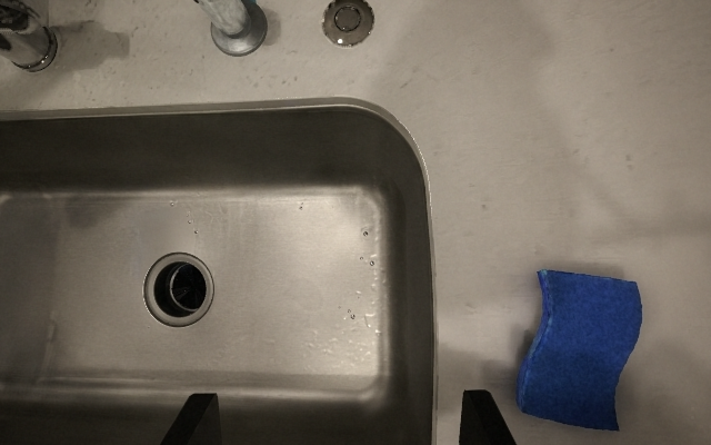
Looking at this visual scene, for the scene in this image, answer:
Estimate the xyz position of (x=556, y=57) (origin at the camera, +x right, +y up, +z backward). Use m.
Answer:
(0.169, 0.139, -0.305)

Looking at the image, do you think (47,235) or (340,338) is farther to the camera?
(47,235)

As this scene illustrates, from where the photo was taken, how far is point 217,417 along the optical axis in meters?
0.10

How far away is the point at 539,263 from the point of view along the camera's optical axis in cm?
29.8

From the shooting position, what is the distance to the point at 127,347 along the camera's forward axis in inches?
22.88

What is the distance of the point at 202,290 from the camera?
0.64m

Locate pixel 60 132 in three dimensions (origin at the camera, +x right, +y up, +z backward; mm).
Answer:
(-326, 99, -399)

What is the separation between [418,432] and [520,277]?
209 mm

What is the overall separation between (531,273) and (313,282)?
337 millimetres

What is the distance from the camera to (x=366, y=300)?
54.5 cm

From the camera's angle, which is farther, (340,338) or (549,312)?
(340,338)

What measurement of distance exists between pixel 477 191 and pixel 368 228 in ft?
0.85

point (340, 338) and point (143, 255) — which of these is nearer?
point (340, 338)

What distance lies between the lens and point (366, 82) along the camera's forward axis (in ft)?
1.05

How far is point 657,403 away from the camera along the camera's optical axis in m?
0.28

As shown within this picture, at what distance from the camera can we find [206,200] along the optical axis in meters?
0.57

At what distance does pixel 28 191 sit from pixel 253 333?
1.461ft
